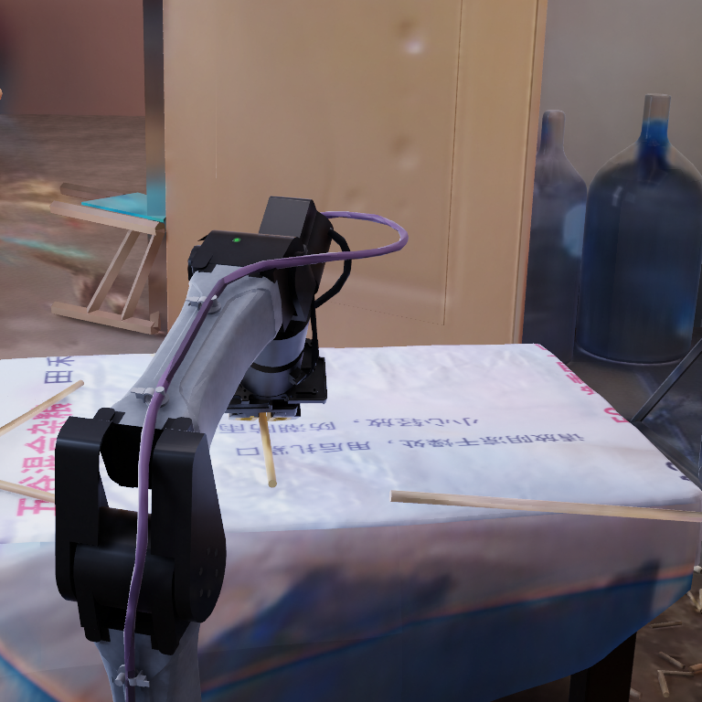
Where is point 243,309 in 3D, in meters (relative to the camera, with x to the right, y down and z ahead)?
(-0.074, -0.029, 0.849)

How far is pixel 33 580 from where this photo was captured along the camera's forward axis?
3.161 ft

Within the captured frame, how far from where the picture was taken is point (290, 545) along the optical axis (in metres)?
1.005

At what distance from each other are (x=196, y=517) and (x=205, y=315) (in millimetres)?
150

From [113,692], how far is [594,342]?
6.007 ft

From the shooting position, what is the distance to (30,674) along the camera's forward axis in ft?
3.136

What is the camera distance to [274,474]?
1001 mm

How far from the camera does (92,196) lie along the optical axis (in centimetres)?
281.1

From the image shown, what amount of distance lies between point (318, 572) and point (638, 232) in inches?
61.43

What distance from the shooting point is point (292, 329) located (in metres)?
0.962

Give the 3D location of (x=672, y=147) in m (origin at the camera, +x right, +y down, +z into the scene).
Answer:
(0.637, -0.403, 2.429)

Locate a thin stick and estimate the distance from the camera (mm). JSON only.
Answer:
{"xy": [263, 434], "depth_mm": 1075}

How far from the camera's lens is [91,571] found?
758 mm

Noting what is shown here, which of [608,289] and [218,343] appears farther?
[608,289]

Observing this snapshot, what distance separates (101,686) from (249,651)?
119 millimetres

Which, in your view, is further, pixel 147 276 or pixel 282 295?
pixel 147 276

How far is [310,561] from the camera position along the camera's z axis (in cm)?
100.3

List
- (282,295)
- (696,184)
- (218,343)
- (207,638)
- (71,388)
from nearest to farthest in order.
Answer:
(218,343) < (282,295) < (207,638) < (71,388) < (696,184)
